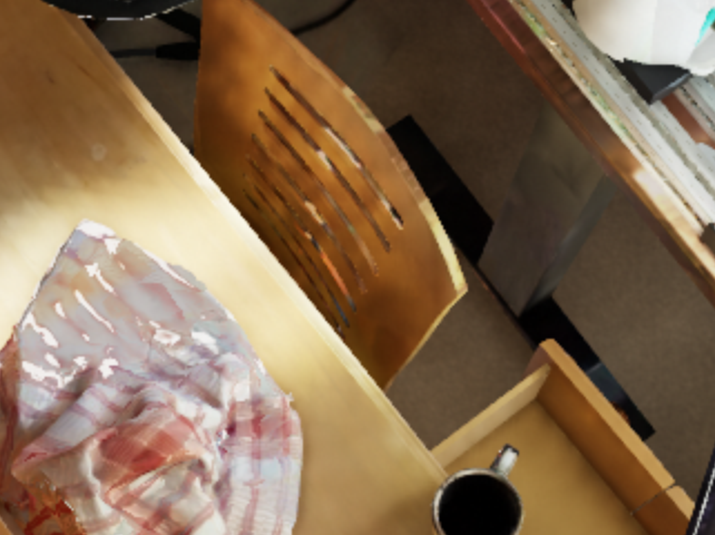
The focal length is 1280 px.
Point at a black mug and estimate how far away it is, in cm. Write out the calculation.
Location: (475, 513)
Edges: (432, 507), (521, 500)
Size in pixels = √((521 - 432)² + (507 - 500)²) = 89 px
Real size ≈ 7.3 cm
Depth = focal length · real size / size in pixels = 1280 · 7.3 / 89 = 105.0 cm
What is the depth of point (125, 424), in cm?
101.9
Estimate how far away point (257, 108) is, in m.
1.311
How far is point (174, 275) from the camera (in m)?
1.178
